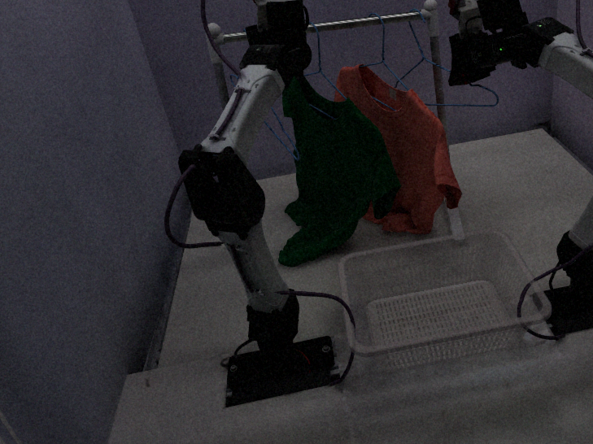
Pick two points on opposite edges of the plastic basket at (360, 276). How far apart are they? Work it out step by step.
Physical size: about 24.4 cm
Opposite edges: (433, 237), (455, 358)
Apparent size = sqrt((455 - 433)^2 + (358 - 237)^2) = 123 px
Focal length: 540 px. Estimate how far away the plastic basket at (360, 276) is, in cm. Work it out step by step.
Distance = focal length * physical size / apparent size = 540 * 24.4 / 123 = 107.1 cm
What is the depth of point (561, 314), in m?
1.041
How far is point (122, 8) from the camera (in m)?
1.364
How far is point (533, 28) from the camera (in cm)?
90.1
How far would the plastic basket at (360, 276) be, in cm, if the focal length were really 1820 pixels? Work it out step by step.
Distance = focal length * physical size / apparent size = 1820 * 24.4 / 123 = 361.0 cm
